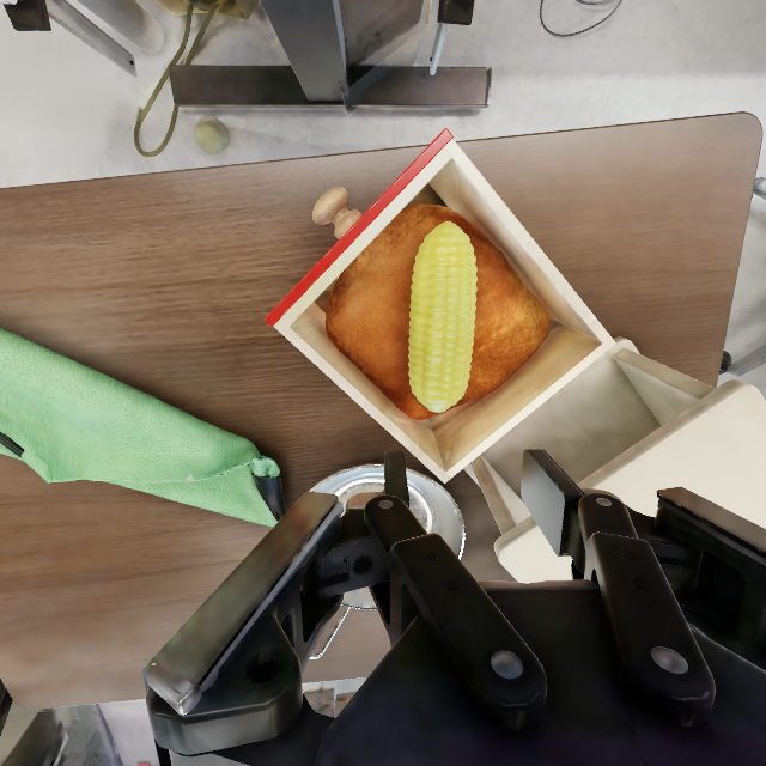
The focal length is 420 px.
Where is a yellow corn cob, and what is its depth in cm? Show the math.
Pixel: (439, 304)
Edge pixels: (438, 412), (447, 221)
Apparent span = sqrt((447 - 438)**2 + (412 - 221)**2) = 191 px
Physical span ~ 9.2 cm
Depth = focal length * physical span / apparent span = 420 * 9.2 / 191 = 20.2 cm
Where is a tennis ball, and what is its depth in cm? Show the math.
Pixel: (207, 135)
Edge pixels: (199, 147), (222, 124)
Apparent span = sqrt((222 - 199)**2 + (147 - 124)**2) = 33 px
Physical span ~ 6.1 cm
Depth = focal length * physical span / apparent span = 420 * 6.1 / 33 = 77.6 cm
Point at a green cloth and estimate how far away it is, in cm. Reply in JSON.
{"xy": [91, 432], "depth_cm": 29.9}
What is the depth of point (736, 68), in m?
0.837
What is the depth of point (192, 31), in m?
0.799
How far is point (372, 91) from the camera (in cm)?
79.5
